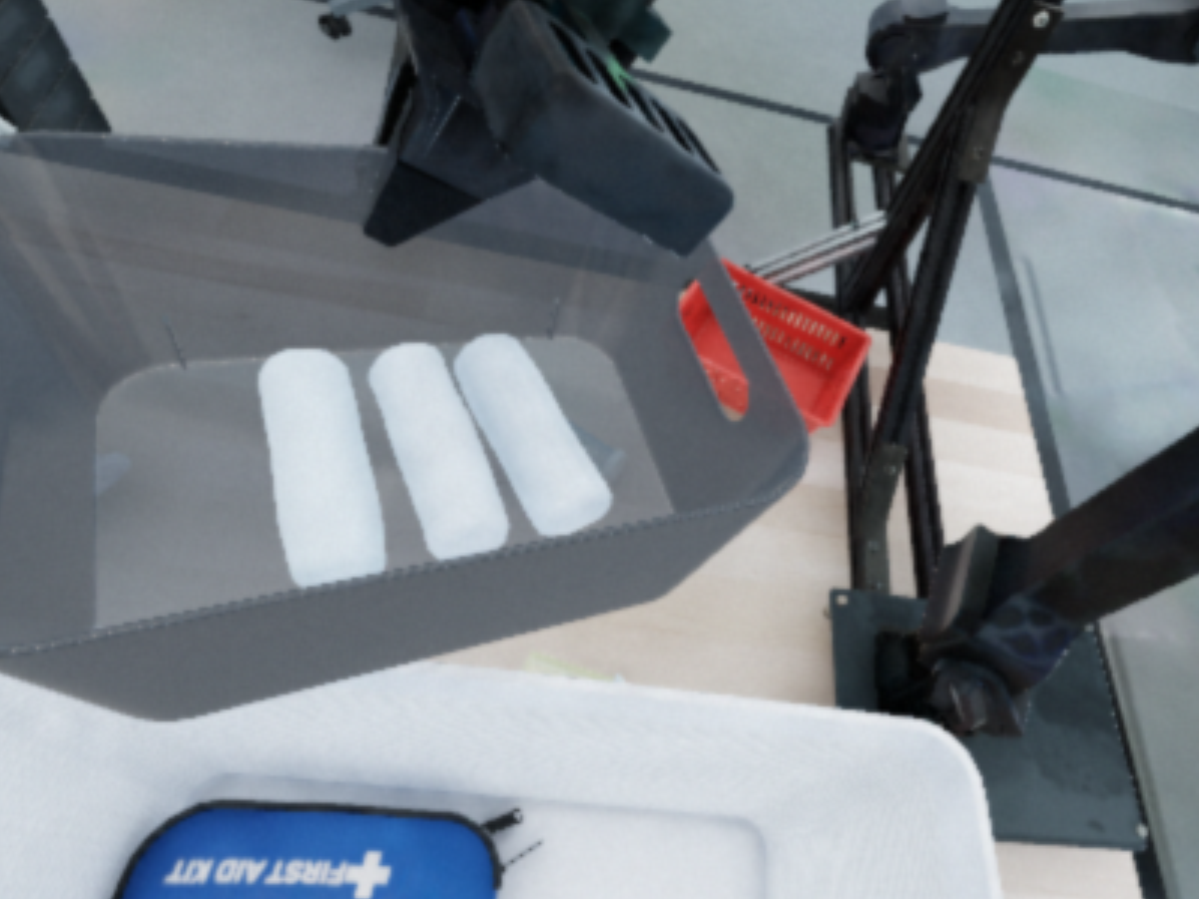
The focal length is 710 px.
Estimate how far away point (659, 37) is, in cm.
19.1
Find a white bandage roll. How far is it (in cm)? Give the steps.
Pixel: (566, 497)
Opposite edges: (496, 451), (563, 415)
Apparent size = sqrt((563 - 496)^2 + (451 - 415)^2) = 76 px
Physical size: about 2.6 cm
Distance from the camera = focal length * physical size / apparent size = 710 * 2.6 / 76 = 24.3 cm
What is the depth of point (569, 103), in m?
0.127
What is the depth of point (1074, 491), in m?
1.749
